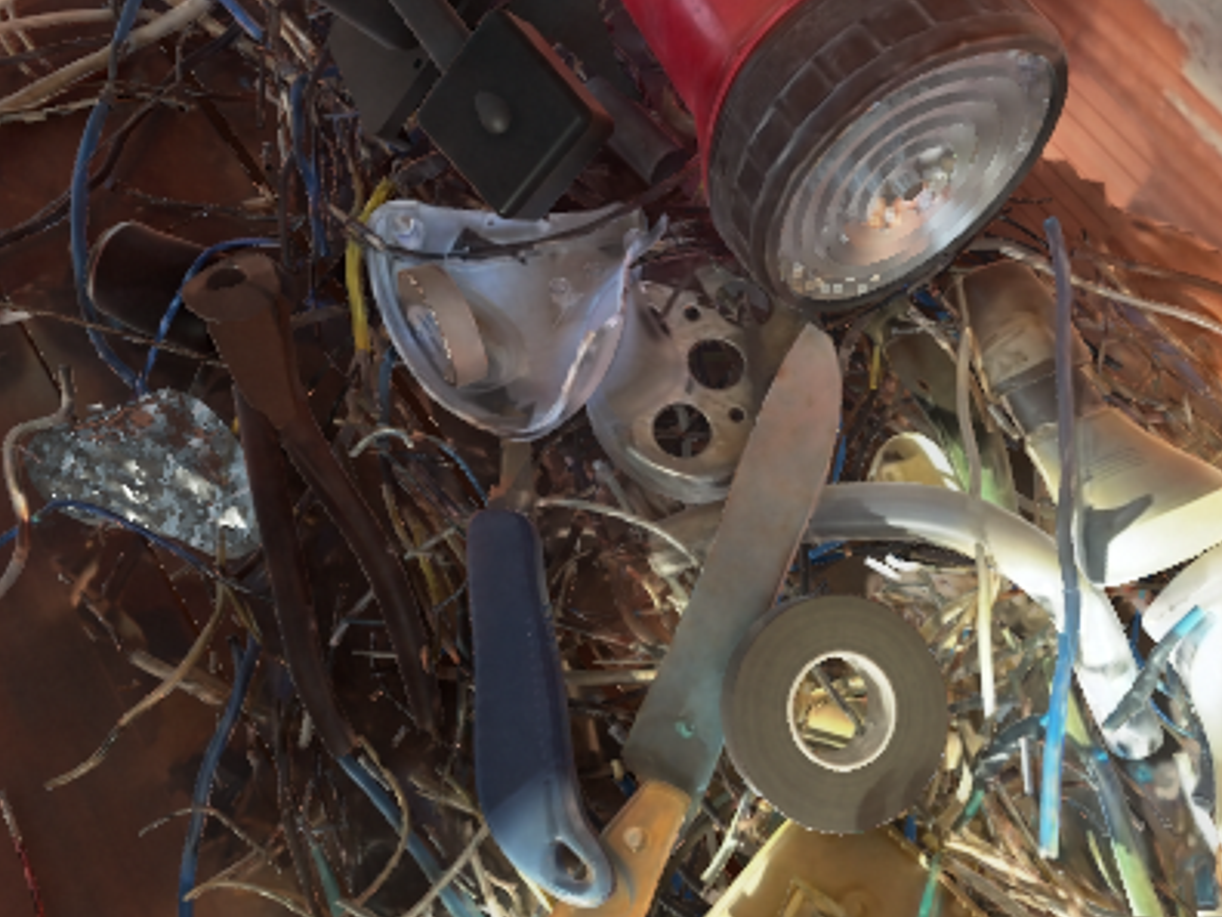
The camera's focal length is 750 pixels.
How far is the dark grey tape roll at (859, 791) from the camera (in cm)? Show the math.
Real size ≈ 7.4 cm
Edge pixels: (752, 626), (922, 796)
Apparent size = √((922 - 752)² + (796 - 626)²) = 240 px
Distance from the camera = focal length × real size / apparent size = 750 × 7.4 / 240 = 23.1 cm
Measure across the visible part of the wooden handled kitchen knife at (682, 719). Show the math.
Real size ≈ 2.9 cm
Edge pixels: (642, 702), (725, 738)
Apparent size = √((725 - 642)² + (738 - 702)²) = 90 px
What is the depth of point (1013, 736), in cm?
24.3
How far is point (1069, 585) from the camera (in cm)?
23.9
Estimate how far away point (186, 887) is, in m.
0.248
